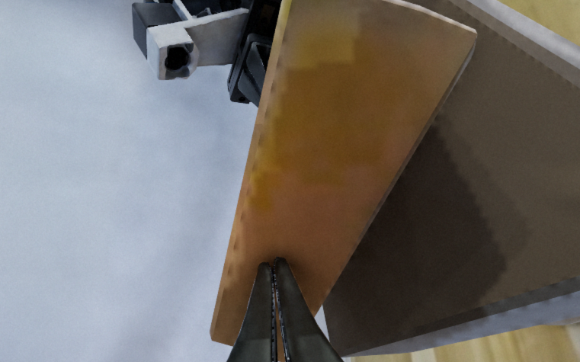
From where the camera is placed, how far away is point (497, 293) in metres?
0.084

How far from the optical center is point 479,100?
0.096m

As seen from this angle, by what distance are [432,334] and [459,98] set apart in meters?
0.094

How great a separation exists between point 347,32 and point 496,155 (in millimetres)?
66

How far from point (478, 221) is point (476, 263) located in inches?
0.54

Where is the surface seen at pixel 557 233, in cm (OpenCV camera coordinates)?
(6.8, 1.4, 7.3)

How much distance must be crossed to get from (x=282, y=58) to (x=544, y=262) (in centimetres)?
8.6

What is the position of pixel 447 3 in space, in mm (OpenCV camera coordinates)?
(64, -73, 113)

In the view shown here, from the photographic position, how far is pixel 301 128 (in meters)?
0.071

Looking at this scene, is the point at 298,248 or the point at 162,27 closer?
the point at 298,248

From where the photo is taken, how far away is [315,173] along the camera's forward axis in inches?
3.06

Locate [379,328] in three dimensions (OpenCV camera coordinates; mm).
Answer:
(42, 70, 128)

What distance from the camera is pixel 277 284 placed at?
0.081m

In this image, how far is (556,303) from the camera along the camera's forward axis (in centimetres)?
8.1

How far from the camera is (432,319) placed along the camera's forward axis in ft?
0.338

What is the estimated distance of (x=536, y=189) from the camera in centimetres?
7.8

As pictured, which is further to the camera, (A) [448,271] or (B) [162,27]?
(B) [162,27]

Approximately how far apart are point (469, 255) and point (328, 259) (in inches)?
1.84

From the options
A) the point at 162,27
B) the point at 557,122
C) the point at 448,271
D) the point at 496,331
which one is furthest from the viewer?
the point at 162,27

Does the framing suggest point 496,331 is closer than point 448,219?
No

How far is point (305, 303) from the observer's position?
0.072 m

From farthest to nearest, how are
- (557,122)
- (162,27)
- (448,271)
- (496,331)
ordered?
(162,27) > (496,331) > (448,271) > (557,122)
